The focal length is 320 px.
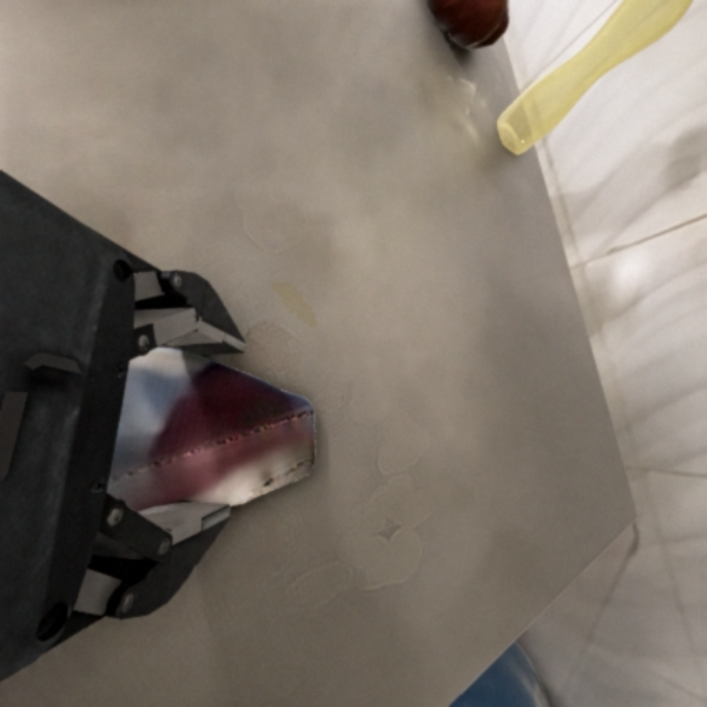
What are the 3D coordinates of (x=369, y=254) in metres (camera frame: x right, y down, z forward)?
(0.012, -0.072, 0.232)

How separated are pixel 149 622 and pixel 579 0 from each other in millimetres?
657

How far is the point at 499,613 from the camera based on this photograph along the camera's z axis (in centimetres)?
22.8

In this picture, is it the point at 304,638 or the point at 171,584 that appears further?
the point at 304,638

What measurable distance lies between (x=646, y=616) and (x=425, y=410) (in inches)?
16.90

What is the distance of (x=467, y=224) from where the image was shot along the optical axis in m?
0.296

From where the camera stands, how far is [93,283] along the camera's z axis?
2.62 inches

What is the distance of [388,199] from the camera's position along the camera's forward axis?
25.2cm

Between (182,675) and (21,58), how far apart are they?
11.53 inches

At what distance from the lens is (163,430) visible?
0.140 metres

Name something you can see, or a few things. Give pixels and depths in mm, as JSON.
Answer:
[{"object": "yellow bottle", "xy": [626, 31], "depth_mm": 255}]

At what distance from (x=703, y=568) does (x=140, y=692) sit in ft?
1.648

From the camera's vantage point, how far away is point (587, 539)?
0.968 ft

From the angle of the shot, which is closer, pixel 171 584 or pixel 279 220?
pixel 171 584

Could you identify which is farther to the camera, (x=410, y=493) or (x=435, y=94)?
(x=435, y=94)

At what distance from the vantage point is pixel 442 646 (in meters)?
0.200

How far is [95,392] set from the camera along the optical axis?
67 mm

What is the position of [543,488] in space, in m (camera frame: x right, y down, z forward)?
(0.167, 0.118, 0.278)
